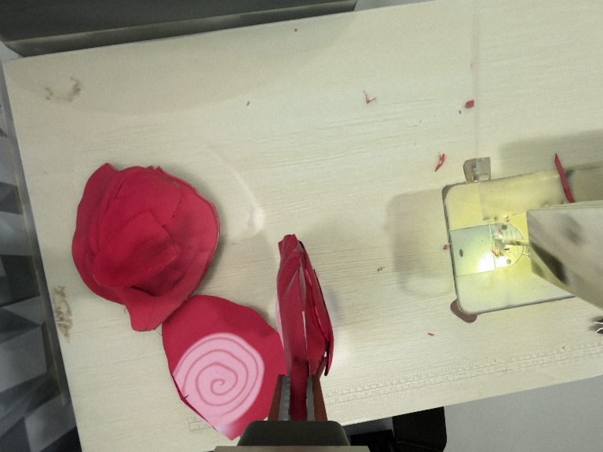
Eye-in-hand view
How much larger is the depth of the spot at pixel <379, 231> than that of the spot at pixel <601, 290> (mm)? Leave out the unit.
119

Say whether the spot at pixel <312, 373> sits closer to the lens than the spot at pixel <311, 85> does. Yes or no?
Yes.

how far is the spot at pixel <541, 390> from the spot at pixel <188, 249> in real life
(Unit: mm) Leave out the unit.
1778

